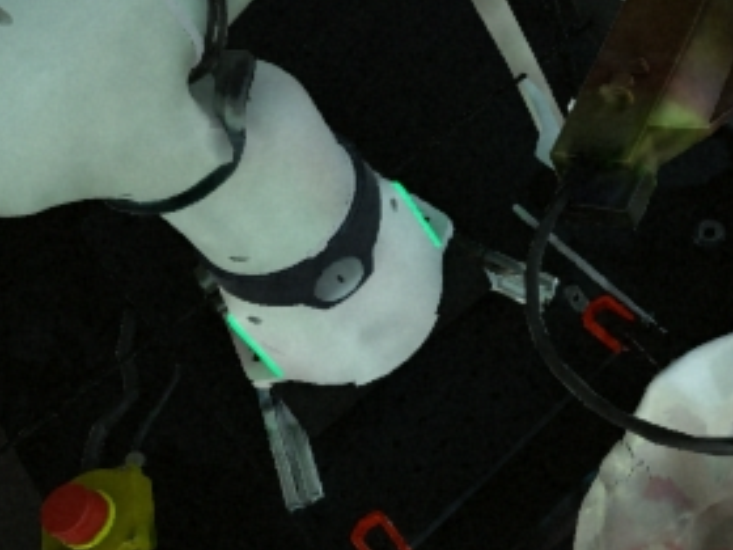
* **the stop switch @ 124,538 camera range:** 0.75 m
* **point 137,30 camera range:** 0.48 m
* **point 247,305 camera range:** 0.70 m
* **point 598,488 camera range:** 0.57 m
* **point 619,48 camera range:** 0.38 m
